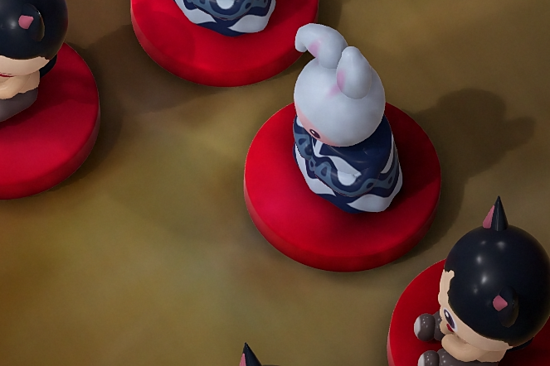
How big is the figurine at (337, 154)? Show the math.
Real span ~ 4.4 cm
Edges: (263, 124), (439, 196)
Span in pixels = sqrt((439 - 263)**2 + (196 - 124)**2) = 190 px
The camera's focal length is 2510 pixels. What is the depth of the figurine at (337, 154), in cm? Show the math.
Depth = focal length * real span / span in pixels = 2510 * 4.4 / 190 = 58.1 cm
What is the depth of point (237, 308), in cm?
56.4
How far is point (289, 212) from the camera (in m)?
0.570
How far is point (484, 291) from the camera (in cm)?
51.4
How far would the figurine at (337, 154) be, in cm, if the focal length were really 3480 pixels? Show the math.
Depth = focal length * real span / span in pixels = 3480 * 4.4 / 190 = 80.6 cm
